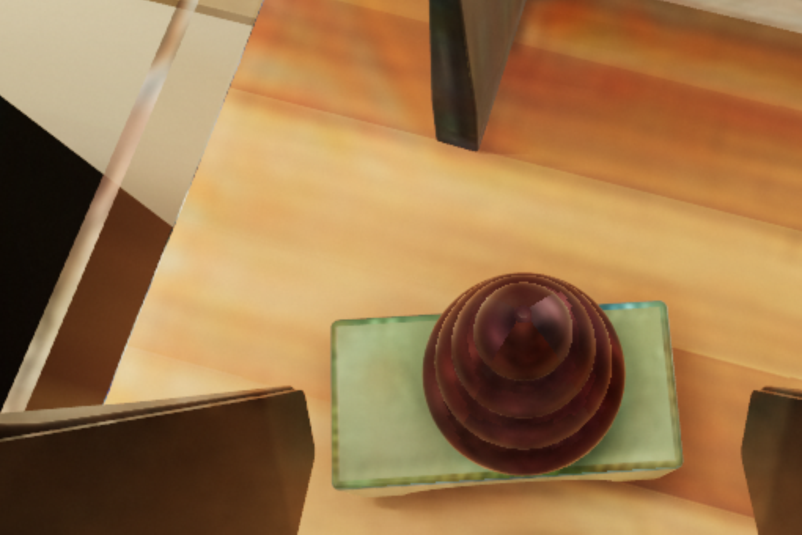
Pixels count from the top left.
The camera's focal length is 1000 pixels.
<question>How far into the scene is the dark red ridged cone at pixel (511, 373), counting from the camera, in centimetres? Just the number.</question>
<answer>13.4</answer>
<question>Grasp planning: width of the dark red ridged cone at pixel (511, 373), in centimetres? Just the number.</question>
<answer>3.4</answer>
